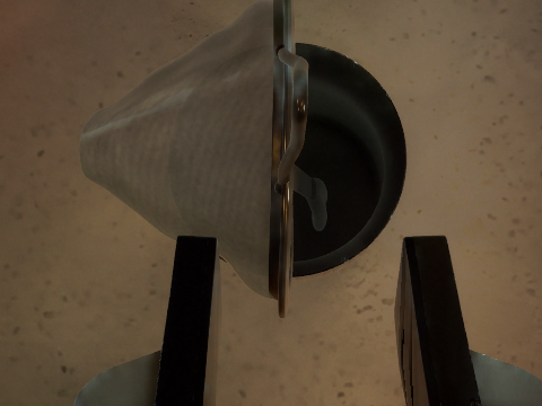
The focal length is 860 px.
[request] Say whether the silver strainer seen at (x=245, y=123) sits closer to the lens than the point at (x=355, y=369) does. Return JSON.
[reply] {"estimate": true}
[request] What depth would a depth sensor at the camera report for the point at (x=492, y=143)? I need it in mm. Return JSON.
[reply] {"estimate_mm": 441}
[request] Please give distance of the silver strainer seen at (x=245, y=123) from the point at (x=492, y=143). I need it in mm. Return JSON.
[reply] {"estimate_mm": 257}
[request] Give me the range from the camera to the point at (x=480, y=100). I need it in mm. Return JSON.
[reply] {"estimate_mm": 443}
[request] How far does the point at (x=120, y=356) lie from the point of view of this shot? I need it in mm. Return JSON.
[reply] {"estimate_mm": 446}
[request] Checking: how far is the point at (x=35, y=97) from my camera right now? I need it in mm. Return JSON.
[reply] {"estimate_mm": 458}
